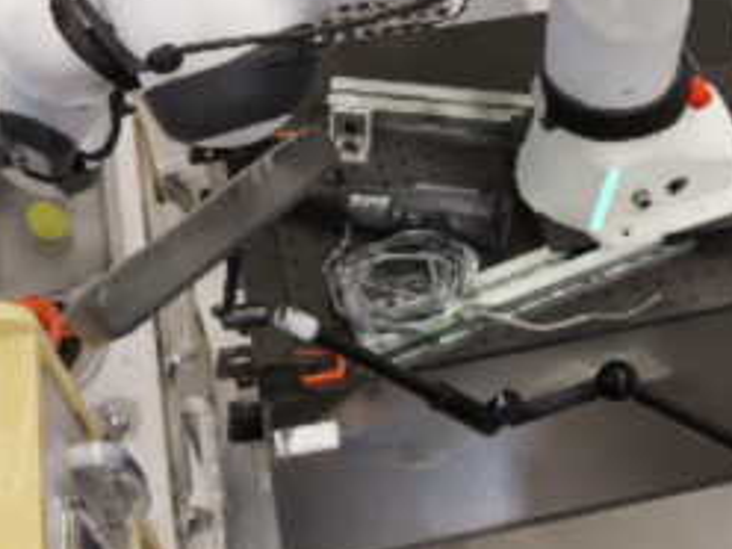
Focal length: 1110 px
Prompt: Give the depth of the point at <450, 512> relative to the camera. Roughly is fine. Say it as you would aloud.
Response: Ninety centimetres

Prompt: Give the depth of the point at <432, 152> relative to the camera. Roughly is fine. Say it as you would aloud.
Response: One hundred twelve centimetres

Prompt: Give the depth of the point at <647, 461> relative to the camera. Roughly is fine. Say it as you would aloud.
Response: Ninety-two centimetres

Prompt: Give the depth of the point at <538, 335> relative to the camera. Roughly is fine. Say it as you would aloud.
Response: Ninety-eight centimetres

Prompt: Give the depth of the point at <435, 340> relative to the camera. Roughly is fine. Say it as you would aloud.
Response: Ninety-seven centimetres

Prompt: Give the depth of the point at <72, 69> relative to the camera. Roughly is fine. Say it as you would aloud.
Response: Seventy-one centimetres

